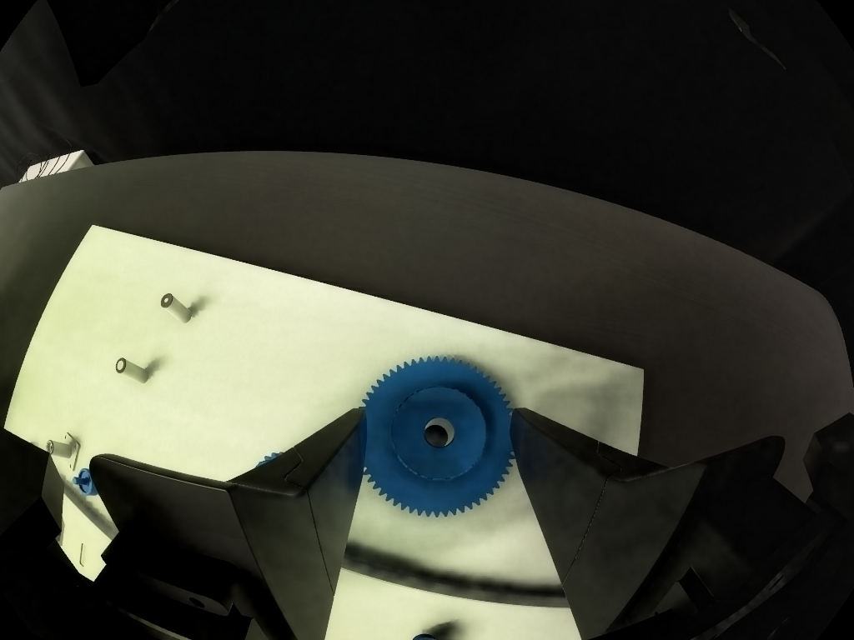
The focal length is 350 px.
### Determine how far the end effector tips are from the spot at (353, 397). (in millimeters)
46

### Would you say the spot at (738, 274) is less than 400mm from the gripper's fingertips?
Yes.

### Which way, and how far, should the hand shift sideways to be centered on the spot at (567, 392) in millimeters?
60 to the right

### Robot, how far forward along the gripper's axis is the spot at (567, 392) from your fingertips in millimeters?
32

